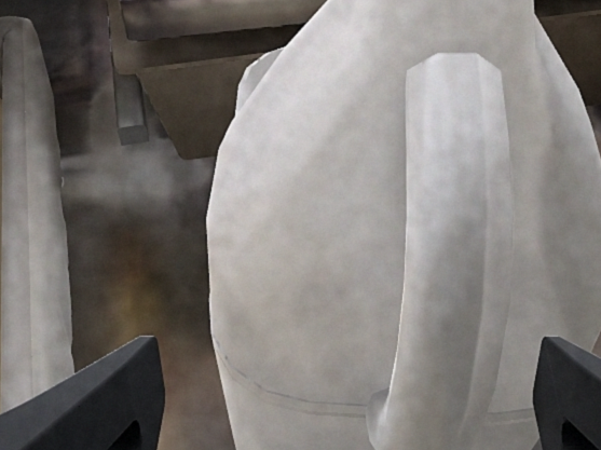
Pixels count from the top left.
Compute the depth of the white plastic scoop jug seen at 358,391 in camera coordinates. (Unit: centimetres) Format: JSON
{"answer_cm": 18}
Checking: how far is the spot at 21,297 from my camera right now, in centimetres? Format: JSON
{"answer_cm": 26}
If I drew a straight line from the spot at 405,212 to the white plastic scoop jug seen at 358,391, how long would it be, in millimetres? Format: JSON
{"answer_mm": 58}
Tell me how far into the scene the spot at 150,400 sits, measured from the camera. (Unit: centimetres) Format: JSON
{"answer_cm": 11}
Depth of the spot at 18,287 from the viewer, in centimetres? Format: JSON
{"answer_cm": 26}
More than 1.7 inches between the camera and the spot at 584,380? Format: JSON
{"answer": true}
